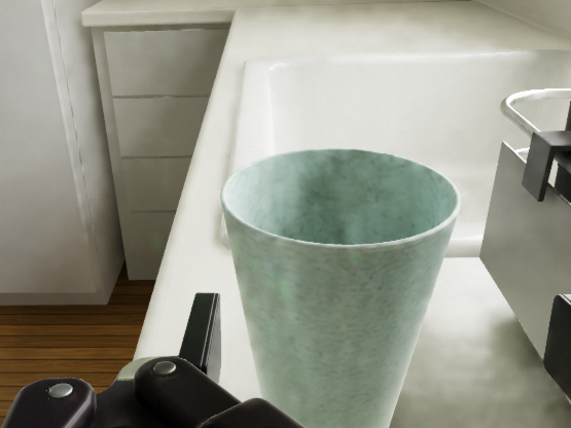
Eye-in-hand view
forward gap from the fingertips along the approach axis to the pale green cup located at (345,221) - 10.6 centimetres
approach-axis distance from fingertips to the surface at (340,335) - 3.1 centimetres
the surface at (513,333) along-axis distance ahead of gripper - 16.2 centimetres
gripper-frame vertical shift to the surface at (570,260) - 1.8 centimetres down
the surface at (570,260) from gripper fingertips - 13.4 centimetres
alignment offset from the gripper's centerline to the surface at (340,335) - 0.4 centimetres to the left and 2.7 centimetres down
